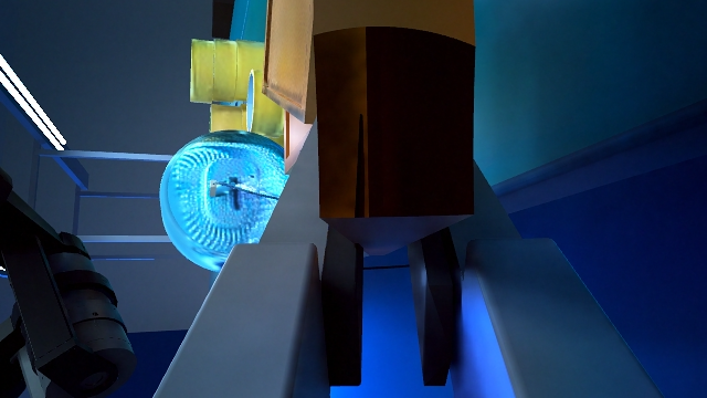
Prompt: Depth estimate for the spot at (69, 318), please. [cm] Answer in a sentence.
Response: In camera coordinates, the spot at (69, 318) has a depth of 32.9 cm.

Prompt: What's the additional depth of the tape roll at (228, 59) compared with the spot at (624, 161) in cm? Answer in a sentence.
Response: The additional distance from the camera to the tape roll at (228, 59), beyond the spot at (624, 161), is 47.9 cm.

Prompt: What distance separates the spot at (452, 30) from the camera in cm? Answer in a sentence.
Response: The spot at (452, 30) appears at a camera distance of 1.7 cm.

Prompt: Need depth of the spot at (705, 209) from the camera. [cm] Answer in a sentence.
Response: The distance from the camera to the spot at (705, 209) is 89.6 cm.

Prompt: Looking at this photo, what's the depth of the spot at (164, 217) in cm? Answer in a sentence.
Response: The distance from the camera to the spot at (164, 217) is 51.9 cm.

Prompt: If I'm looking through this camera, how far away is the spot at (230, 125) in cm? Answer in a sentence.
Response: The camera depth at the spot at (230, 125) is 70.0 cm.

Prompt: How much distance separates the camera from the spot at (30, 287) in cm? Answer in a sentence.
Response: The depth of the spot at (30, 287) is 34.2 cm.

